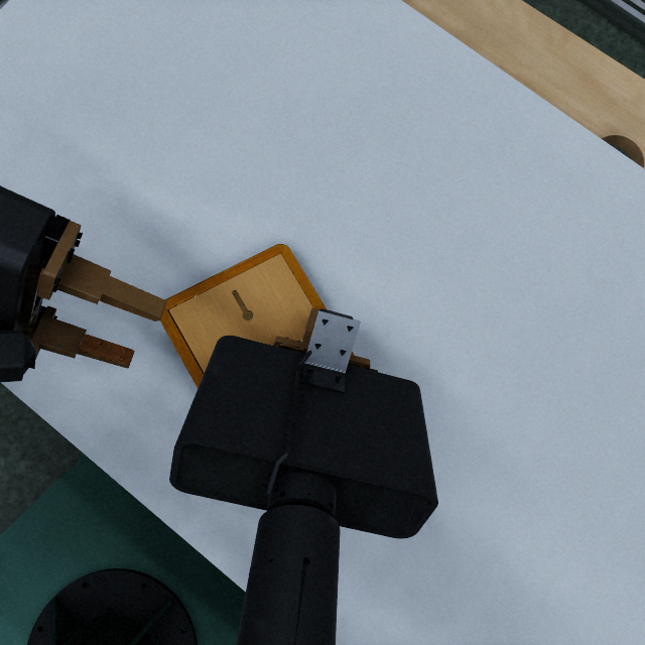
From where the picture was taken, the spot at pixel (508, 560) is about 41.1 cm away.
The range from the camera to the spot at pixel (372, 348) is 43.6 cm.
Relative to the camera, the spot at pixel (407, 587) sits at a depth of 40.9 cm.
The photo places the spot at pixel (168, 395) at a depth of 43.2 cm.
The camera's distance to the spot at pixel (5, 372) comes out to 28.2 cm.
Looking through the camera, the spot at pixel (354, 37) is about 47.6 cm away.
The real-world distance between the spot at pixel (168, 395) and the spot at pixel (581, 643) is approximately 39.0 cm.
